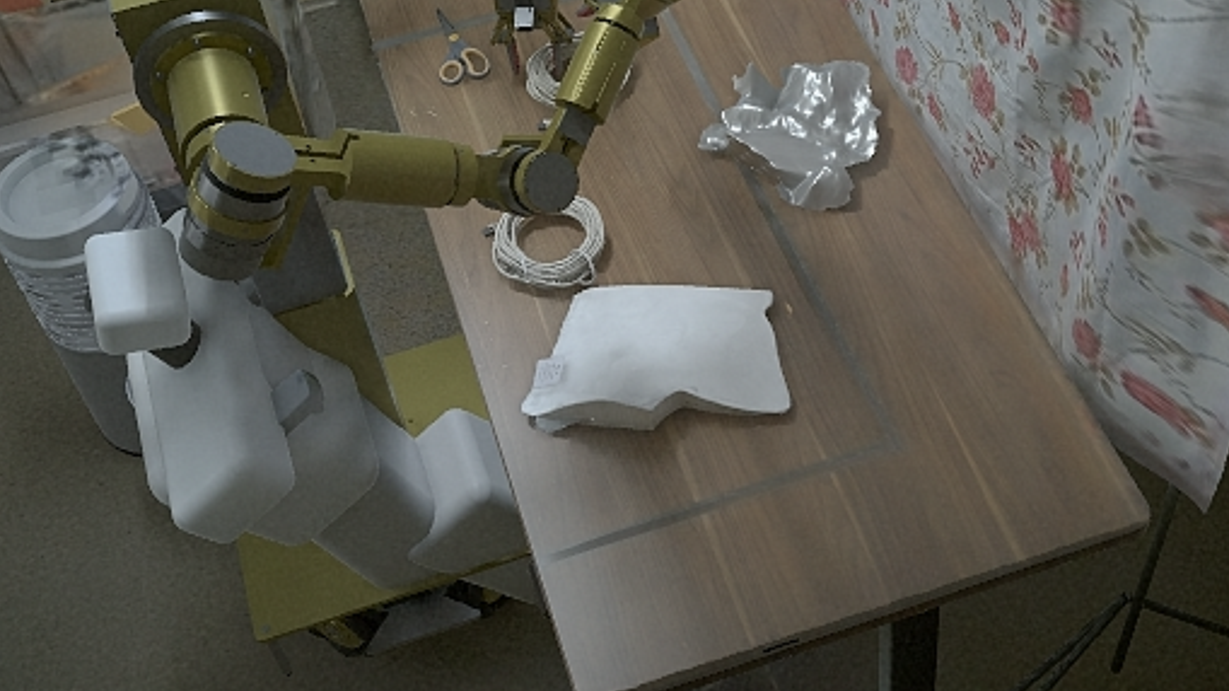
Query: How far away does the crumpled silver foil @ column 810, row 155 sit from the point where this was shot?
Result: ~2.54 m
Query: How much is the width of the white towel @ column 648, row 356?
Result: ~0.31 m
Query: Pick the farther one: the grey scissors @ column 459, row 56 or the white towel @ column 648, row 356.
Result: The grey scissors
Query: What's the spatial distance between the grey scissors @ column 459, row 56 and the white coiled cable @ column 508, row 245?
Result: ~0.42 m
